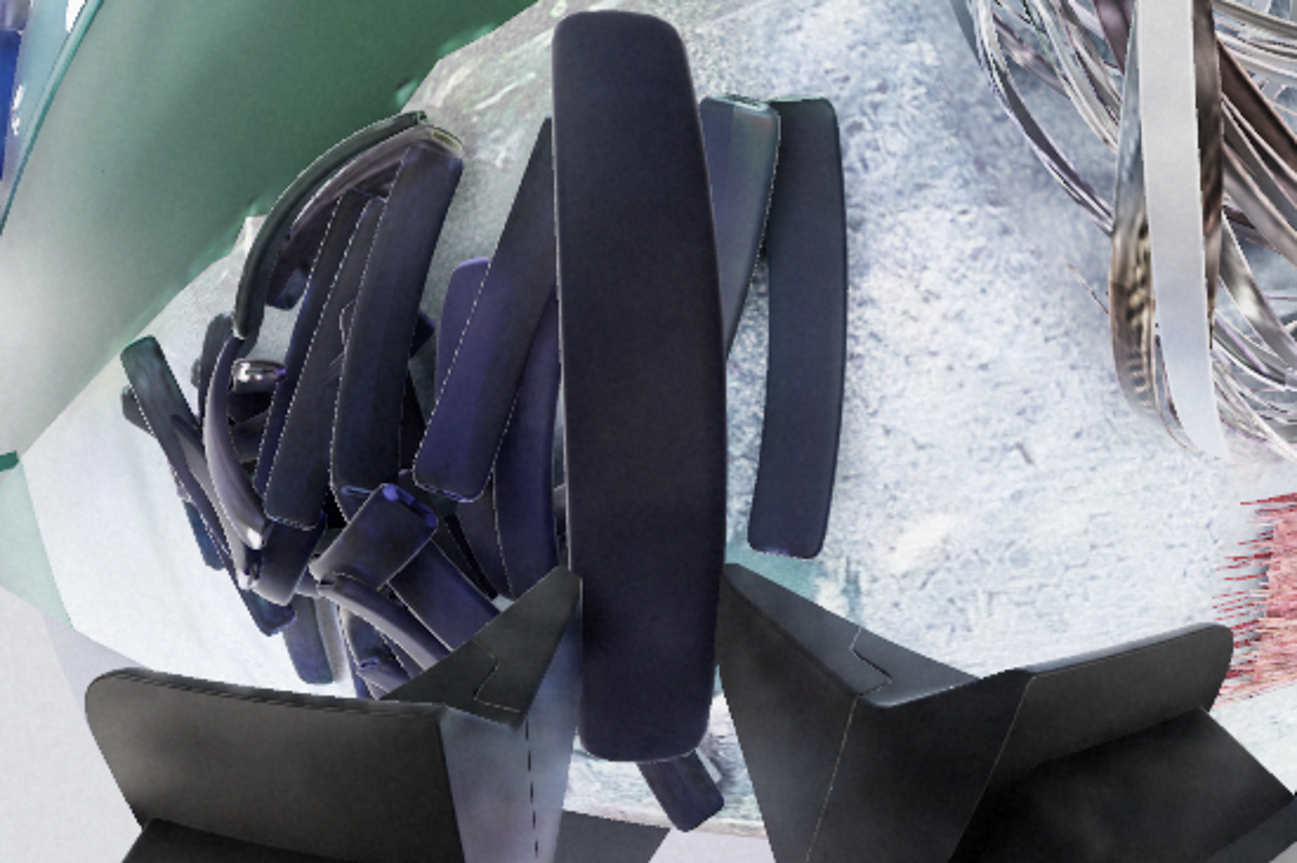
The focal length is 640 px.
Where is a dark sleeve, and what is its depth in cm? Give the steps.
Location: (654, 654)
Edge pixels: (561, 388), (726, 382)
Size in the image = sqrt((726 - 561)**2 + (388 - 382)**2) = 165 px
Actual size ~ 2.5 cm
Depth = focal length * actual size / size in the image = 640 * 2.5 / 165 = 9.7 cm
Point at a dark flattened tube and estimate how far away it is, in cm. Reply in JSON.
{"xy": [788, 498], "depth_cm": 19.1}
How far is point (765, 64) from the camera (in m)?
0.18
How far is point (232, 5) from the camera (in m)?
0.33
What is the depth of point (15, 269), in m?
0.79
